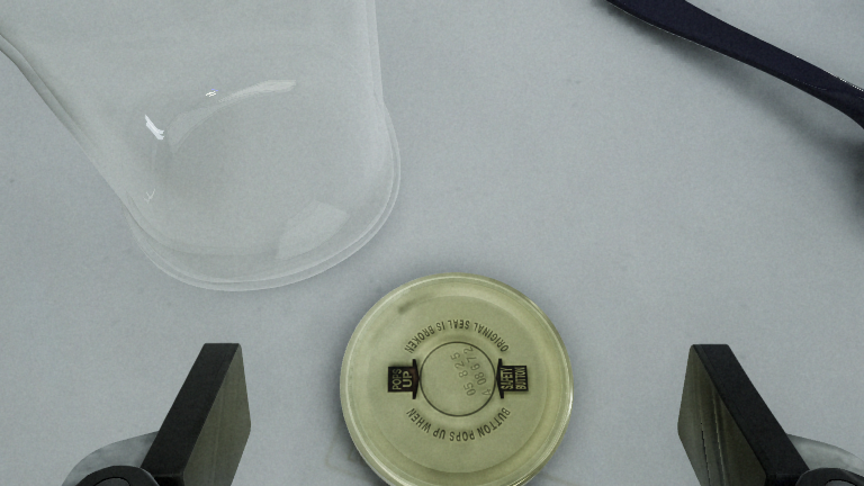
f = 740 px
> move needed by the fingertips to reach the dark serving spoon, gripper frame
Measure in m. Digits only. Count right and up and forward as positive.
(0.128, 0.033, 0.101)
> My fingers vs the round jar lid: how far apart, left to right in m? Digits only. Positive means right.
0.004
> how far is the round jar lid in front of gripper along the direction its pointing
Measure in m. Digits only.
0.033
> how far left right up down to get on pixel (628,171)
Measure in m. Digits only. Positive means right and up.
(0.060, 0.007)
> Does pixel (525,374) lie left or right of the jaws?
right
